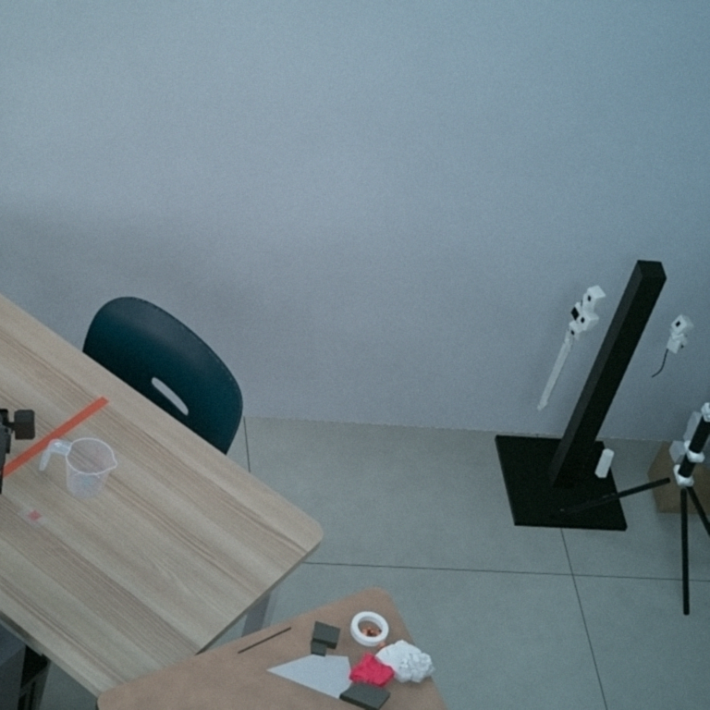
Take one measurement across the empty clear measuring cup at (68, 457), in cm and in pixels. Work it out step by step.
True size ≈ 13.4 cm
Edges: (48, 445), (107, 479)
Size in pixels = √((107 - 48)² + (479 - 445)²) = 68 px
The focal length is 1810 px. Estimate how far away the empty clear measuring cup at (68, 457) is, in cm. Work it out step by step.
Distance = focal length · true size / size in pixels = 1810 · 13.4 / 68 = 356.7 cm
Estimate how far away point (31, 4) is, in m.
3.799
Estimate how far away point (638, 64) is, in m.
4.024
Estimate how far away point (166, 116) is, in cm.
403.2
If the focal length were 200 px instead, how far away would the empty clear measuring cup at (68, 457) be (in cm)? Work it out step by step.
Distance = focal length · true size / size in pixels = 200 · 13.4 / 68 = 39.4 cm
